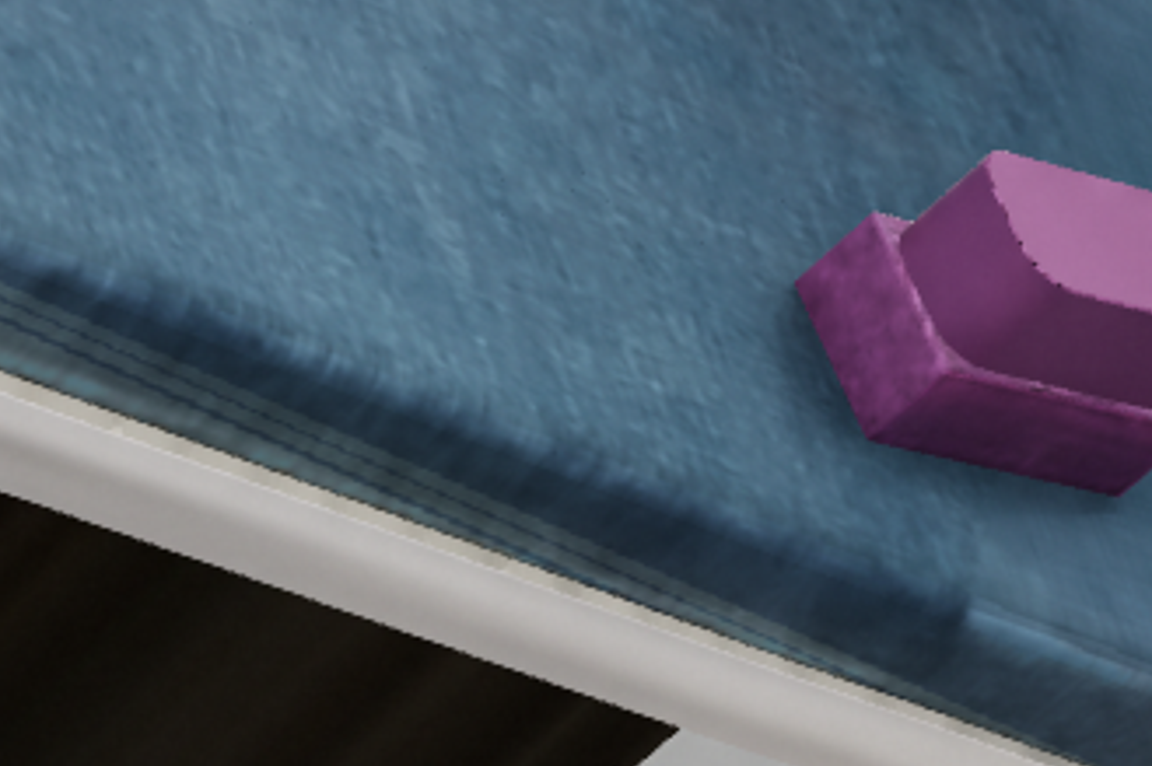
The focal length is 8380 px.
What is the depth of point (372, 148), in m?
1.216
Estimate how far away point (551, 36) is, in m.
1.275
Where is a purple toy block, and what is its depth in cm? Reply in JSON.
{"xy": [1066, 288], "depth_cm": 125.9}
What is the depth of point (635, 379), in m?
1.230
